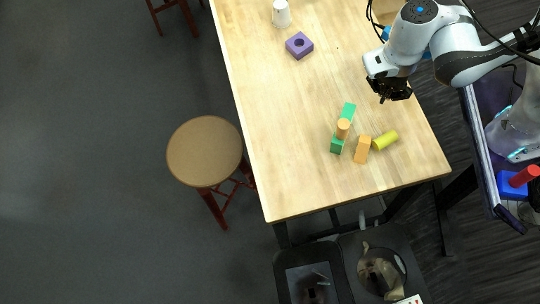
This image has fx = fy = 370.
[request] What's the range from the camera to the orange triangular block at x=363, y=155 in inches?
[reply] 46.4 in
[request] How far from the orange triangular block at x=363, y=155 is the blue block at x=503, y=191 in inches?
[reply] 18.1 in
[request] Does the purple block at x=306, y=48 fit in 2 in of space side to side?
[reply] No
